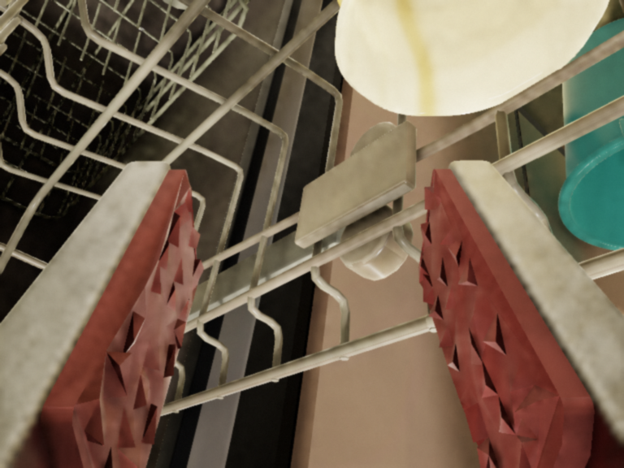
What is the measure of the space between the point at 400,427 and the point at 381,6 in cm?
28.6

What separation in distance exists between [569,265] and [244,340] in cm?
27.0

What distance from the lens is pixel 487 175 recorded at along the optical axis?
65 millimetres

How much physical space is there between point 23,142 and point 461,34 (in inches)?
26.79

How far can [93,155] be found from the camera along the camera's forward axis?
0.270m

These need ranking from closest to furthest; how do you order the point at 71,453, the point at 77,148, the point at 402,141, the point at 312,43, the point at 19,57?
the point at 71,453 < the point at 402,141 < the point at 77,148 < the point at 312,43 < the point at 19,57

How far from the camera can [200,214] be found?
0.991 feet

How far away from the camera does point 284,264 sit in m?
0.228

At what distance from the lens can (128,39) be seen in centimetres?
68.3

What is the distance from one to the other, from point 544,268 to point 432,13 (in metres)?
0.147

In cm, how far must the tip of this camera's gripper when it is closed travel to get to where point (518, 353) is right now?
3.7

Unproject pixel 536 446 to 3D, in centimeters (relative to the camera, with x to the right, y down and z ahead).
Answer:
(1.6, 1.5, 3.8)

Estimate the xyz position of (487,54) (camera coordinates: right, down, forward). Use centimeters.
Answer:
(4.9, -5.0, 15.4)

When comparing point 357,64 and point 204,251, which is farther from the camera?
point 204,251

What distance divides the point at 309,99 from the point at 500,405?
492 mm

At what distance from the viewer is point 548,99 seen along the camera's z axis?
0.842m

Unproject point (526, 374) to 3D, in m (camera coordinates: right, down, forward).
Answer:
(0.016, 0.010, 0.040)

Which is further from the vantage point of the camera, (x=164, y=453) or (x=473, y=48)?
(x=164, y=453)

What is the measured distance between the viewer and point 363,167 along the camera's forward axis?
0.179 meters

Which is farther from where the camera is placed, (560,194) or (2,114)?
(2,114)

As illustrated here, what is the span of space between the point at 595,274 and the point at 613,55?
68.2 centimetres

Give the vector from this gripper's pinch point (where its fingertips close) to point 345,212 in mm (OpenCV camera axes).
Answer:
(11, -6, 101)

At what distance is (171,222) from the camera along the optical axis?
0.058 m

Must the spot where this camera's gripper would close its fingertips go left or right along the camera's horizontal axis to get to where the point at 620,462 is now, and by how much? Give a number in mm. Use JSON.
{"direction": "right", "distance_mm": 18}

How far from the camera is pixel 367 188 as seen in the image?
0.560 feet

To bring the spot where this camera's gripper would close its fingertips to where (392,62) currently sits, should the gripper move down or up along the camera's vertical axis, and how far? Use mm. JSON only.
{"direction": "up", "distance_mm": 47}

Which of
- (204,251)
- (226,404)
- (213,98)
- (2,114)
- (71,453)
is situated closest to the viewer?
(71,453)
